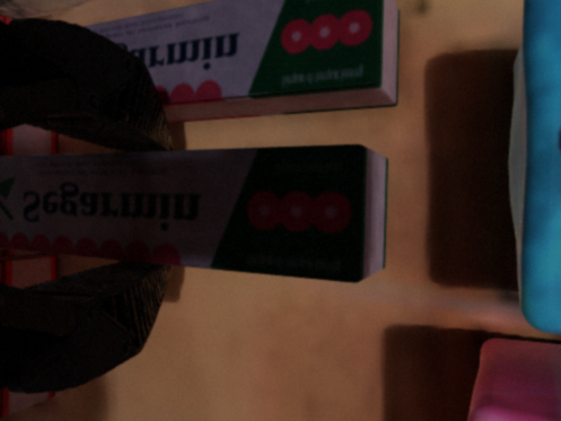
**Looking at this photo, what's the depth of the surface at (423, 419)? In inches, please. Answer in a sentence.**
That's 7.3 in.

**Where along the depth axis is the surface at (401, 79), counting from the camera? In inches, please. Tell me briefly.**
7.6 in or so.

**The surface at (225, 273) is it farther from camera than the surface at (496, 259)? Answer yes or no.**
yes

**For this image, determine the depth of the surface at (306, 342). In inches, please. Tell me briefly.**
Around 8.3 in.

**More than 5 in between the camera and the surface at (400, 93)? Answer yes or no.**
yes

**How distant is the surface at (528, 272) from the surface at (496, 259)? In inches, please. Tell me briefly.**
approx 2.6 in

